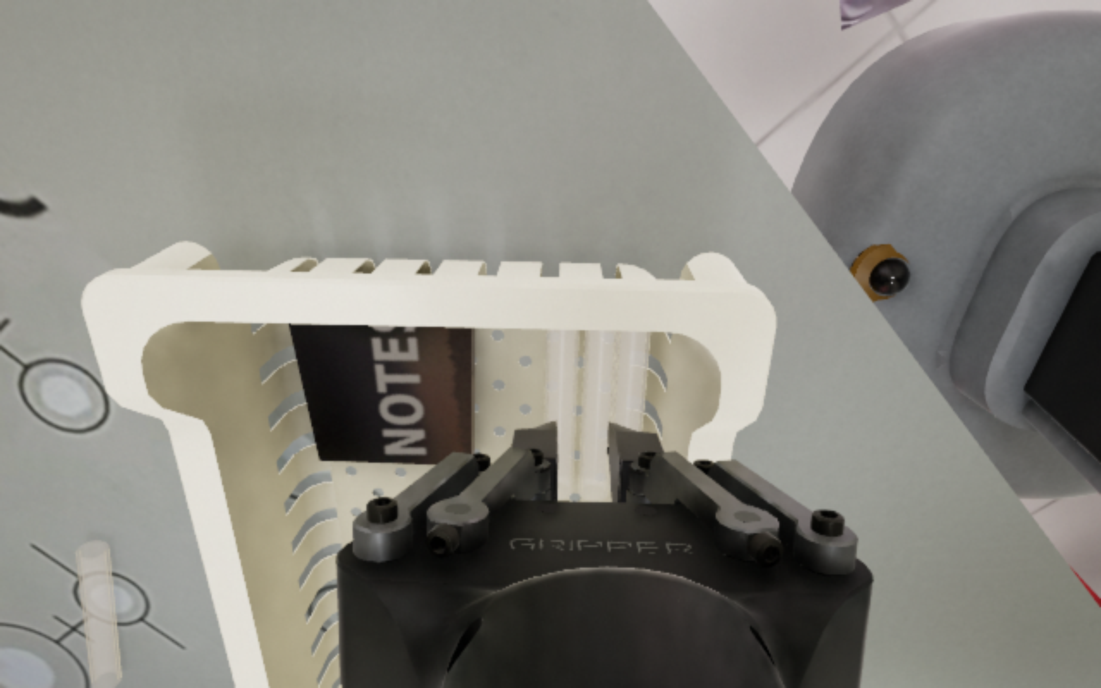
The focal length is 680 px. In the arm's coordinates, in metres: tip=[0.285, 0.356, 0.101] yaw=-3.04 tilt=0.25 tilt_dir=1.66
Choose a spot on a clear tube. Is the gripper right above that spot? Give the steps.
Clear tube: pixel (97, 559)
Spot straight below the gripper: (578, 366)
Gap right in the picture ≈ -0.215 m
Gap up in the picture ≈ -0.099 m
Picture right, in the arm's axes = (cos(yaw), sin(yaw)) = (cos(-3.04), sin(-3.04)) = (-0.995, -0.101)
Picture up, in the arm's axes = (-sin(yaw), cos(yaw)) = (0.101, -0.995)
Move = gap right * picture right + gap up * picture up = -0.215 * (-0.995, -0.101) + (-0.099) * (0.101, -0.995) = (0.204, 0.120) m
Goal = tip + move = (0.285, 0.356) + (0.204, 0.120) = (0.489, 0.476) m
Distance to move = sqrt(0.204^2 + 0.120^2) = 0.237 m
Lined up (within 0.02 m)? 0.237 >= 0.02, so no
